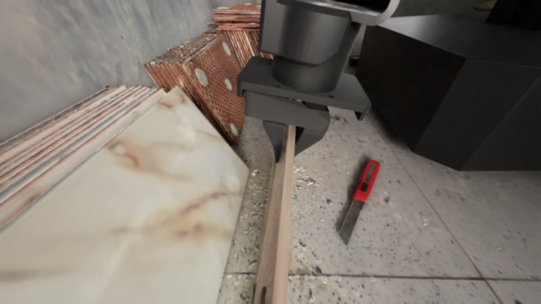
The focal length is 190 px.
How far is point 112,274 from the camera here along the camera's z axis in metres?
0.185

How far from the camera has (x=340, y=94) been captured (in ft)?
0.466

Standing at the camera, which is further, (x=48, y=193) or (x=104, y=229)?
(x=104, y=229)

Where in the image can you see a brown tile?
[215, 84]

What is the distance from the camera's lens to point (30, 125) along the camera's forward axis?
22.5 cm

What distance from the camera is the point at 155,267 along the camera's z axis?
0.220 metres

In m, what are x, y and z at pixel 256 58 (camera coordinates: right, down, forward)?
(-0.013, -0.090, 0.178)

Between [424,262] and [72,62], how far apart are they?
0.624m

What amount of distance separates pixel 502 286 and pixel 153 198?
0.515m

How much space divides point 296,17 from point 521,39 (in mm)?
574

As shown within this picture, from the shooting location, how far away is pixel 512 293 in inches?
10.53

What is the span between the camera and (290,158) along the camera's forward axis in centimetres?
14.7

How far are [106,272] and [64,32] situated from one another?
1.072 feet

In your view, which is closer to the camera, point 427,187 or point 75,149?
point 75,149

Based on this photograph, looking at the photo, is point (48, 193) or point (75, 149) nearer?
point (48, 193)

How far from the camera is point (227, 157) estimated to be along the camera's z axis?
415 millimetres

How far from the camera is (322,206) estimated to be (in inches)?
15.43

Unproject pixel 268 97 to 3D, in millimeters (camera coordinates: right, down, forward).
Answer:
(-2, -41, 140)
